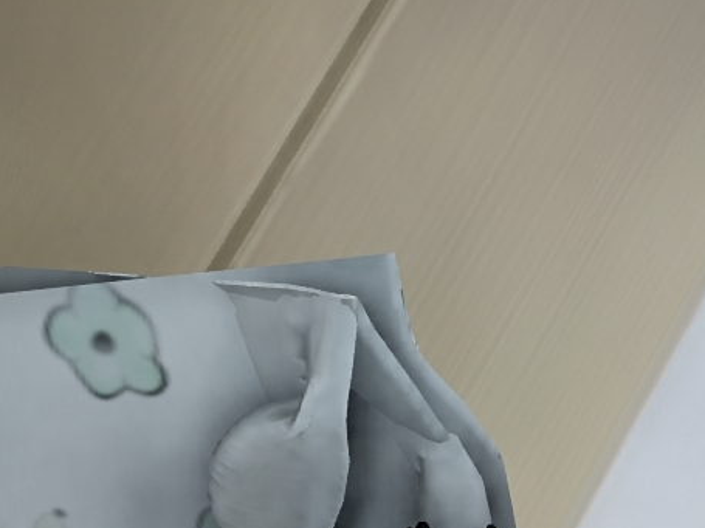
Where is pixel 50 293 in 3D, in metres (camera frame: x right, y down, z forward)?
(-0.041, 0.004, 0.179)

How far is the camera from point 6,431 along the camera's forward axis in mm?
188

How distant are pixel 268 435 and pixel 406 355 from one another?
22 millimetres

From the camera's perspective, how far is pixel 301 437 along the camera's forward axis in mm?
172

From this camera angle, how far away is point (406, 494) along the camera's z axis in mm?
188

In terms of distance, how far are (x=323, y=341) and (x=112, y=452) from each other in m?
0.040

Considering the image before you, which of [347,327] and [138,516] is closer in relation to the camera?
[347,327]

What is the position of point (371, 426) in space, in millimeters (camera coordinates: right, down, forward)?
(3, 23, 184)

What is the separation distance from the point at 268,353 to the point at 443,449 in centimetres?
2.8

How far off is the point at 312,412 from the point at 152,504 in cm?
3.5

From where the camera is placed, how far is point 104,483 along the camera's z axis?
0.191m

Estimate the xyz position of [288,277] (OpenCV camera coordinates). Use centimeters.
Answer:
(-0.8, 0.2, 17.5)

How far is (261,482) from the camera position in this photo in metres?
0.178

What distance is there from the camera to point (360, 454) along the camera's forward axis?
186 millimetres

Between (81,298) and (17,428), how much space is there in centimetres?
2.3

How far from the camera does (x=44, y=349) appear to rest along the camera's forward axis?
18.1 cm

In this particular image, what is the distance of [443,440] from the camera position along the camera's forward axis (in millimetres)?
182

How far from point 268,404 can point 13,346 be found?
0.119 feet

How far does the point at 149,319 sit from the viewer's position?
178mm
